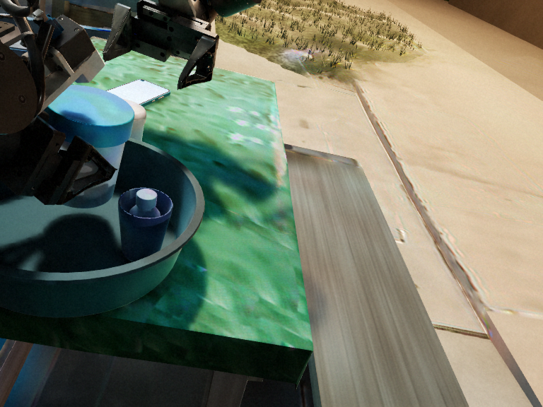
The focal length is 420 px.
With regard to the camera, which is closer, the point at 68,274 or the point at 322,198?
the point at 68,274

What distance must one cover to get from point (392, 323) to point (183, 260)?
0.424m

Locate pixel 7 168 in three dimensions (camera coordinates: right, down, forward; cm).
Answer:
(-22.3, -3.0, 35.6)

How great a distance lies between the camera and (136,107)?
636 mm

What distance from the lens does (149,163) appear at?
0.545 m

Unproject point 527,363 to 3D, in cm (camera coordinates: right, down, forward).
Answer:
(82.2, 51.4, 135.1)

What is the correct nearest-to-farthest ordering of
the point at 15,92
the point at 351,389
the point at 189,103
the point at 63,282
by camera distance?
the point at 15,92 → the point at 63,282 → the point at 351,389 → the point at 189,103

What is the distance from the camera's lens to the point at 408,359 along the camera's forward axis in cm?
68.3

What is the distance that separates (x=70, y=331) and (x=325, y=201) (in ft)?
2.297

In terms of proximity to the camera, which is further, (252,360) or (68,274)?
(252,360)

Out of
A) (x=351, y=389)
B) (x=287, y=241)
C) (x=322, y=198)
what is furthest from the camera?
(x=322, y=198)

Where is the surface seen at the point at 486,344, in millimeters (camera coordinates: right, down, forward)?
(744, 488, 1456)

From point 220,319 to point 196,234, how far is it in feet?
0.443

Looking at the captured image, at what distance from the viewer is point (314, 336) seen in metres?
0.673

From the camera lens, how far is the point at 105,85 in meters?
0.833

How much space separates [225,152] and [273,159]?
0.291ft

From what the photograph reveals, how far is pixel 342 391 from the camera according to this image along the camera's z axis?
0.604m

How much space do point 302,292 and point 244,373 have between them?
0.367 feet

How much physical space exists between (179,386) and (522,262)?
1.574 meters

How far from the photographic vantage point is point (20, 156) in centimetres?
35.2

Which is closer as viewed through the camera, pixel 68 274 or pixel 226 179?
pixel 68 274

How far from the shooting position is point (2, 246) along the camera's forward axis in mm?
440

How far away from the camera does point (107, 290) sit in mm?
381
